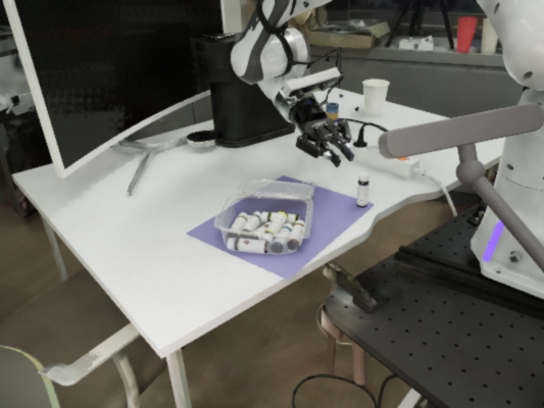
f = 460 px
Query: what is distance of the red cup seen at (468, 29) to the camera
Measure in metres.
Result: Approx. 2.0 m.
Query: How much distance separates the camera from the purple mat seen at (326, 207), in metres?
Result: Approx. 1.0 m.
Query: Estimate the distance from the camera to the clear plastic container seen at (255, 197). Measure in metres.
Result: Approx. 1.0 m.
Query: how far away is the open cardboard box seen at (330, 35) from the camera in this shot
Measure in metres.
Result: Approx. 2.3 m.
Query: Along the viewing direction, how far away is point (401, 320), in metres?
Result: Approx. 0.7 m.
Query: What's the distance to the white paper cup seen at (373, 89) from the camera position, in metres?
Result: Approx. 1.5 m.
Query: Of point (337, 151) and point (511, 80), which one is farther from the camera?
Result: Point (511, 80).
